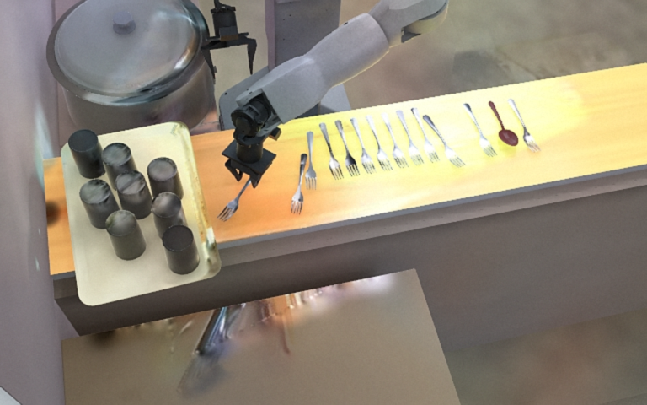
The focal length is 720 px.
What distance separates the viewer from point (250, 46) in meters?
1.770

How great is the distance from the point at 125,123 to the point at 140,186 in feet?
1.146

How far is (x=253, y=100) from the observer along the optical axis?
149.0 cm

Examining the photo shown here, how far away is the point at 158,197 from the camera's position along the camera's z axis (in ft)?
5.068

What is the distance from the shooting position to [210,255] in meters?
1.591

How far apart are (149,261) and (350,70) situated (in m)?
0.598

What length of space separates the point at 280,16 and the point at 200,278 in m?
0.781

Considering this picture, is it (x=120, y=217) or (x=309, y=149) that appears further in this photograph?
(x=309, y=149)

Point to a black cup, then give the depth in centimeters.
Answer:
(186, 246), 148.8 centimeters

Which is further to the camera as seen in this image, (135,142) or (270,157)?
(135,142)

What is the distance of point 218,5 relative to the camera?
1.735m

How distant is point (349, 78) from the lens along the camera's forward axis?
151.4cm

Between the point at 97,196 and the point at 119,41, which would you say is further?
the point at 119,41

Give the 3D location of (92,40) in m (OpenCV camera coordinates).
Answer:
(-0.575, -0.403, 1.800)

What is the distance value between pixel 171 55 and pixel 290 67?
18.00 inches

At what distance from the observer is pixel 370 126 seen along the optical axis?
1.793 meters

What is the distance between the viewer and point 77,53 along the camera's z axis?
5.853ft

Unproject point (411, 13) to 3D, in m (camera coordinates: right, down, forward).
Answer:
(0.181, -0.388, 1.484)
